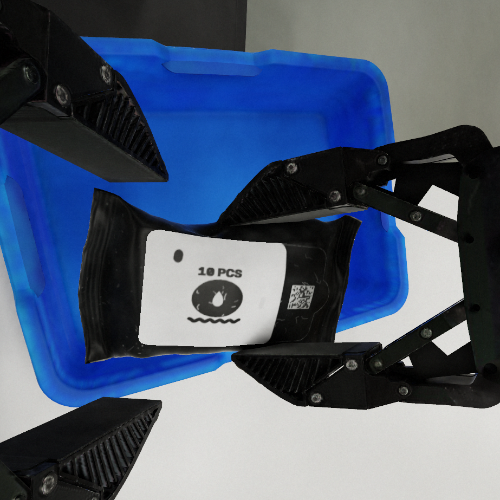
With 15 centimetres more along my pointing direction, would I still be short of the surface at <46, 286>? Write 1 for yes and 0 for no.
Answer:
0
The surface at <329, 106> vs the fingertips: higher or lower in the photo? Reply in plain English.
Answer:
In the photo, the surface at <329, 106> appears higher than the fingertips.
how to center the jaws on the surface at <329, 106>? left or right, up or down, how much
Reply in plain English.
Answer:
Roughly 6.5 centimetres to the right and 18.9 centimetres up.
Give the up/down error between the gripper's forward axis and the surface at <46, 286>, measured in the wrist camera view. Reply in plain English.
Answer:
Jog 0.4 centimetres up.
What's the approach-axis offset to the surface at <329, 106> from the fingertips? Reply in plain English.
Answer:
That'd be 23.6 centimetres.
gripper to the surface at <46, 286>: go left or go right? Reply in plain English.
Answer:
The answer is left.
